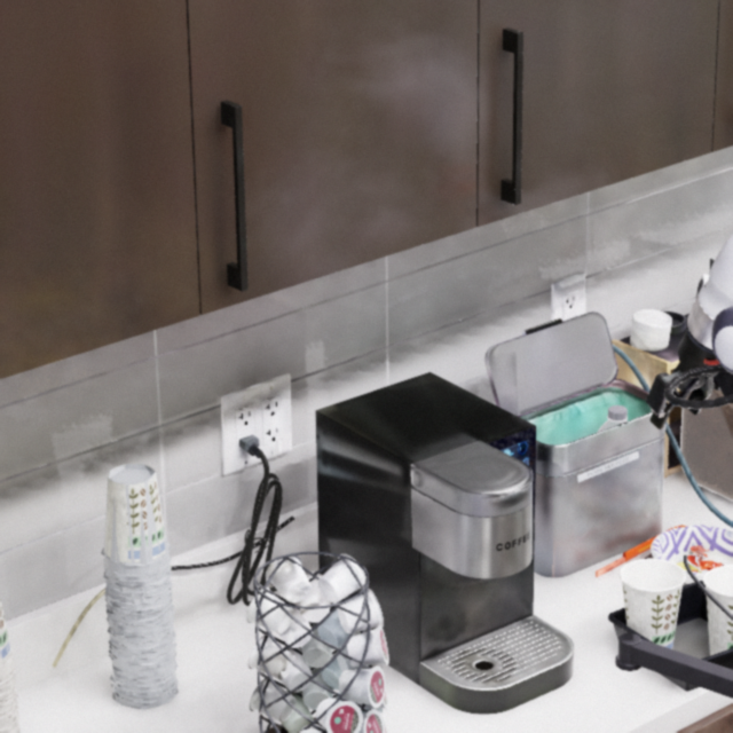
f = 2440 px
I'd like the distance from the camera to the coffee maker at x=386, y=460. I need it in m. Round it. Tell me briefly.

Roughly 3.2 m.

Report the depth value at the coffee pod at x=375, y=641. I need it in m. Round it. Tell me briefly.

3.0 m from the camera.

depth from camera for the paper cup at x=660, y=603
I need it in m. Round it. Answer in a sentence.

It's about 3.3 m away.

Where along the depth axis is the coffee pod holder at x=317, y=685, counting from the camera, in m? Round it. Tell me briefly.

Around 3.0 m.

